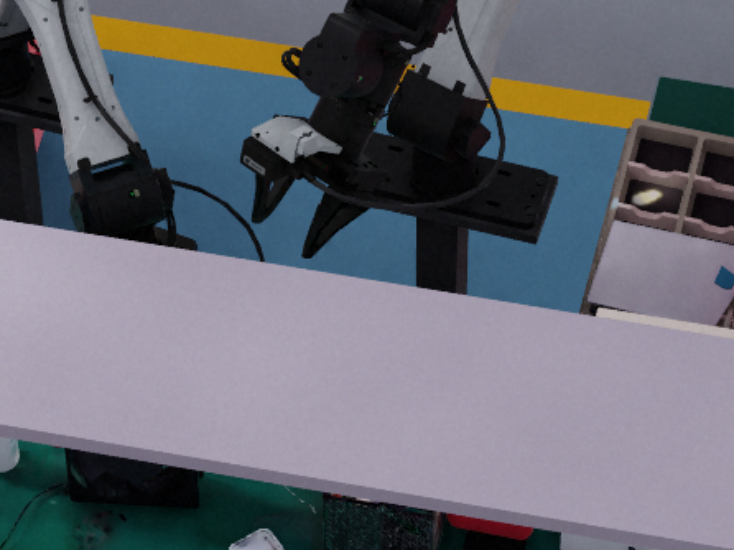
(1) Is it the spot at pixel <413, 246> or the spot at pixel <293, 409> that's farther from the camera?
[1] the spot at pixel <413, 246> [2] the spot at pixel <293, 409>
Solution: 1
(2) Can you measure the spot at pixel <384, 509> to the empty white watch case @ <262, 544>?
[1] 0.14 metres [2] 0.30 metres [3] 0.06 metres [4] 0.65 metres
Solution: 1
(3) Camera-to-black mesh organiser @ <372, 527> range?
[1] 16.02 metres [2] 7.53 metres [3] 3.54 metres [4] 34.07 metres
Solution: 3
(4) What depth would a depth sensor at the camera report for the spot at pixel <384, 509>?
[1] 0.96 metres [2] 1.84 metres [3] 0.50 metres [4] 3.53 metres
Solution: 4
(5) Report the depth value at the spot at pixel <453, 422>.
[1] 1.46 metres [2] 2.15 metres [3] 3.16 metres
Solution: 3
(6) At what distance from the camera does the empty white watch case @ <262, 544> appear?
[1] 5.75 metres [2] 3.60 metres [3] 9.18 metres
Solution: 2
